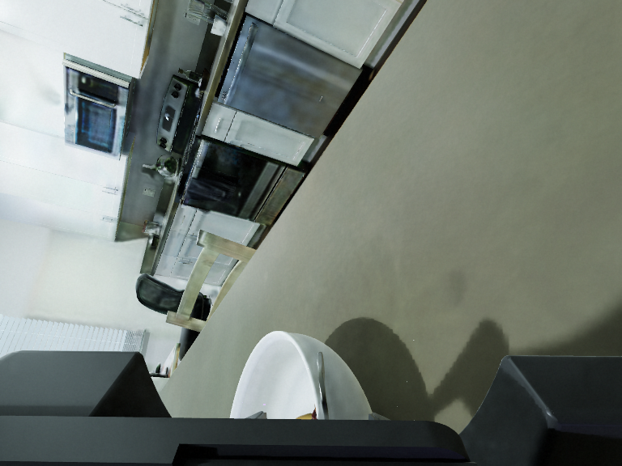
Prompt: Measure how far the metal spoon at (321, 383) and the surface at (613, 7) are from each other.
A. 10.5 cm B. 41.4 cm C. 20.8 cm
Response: C

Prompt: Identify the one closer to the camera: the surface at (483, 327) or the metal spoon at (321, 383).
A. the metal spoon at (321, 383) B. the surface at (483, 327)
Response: A

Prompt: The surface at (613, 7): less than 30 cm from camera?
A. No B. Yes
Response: B

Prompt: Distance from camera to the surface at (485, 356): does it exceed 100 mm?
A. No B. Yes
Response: B

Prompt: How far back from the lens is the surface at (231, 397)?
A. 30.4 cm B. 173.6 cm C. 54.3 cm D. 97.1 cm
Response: C

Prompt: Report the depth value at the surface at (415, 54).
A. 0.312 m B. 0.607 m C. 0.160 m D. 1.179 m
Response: A

